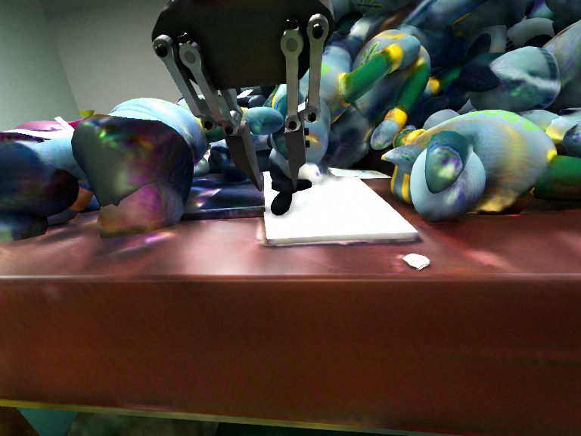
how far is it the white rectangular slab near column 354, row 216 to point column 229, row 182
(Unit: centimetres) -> About 17.8 cm apart.
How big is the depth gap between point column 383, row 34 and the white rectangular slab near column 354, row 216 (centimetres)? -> Point column 383, row 34 is 10.0 cm farther back.
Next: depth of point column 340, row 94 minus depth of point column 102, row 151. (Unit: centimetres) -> 15.6 cm more distance.
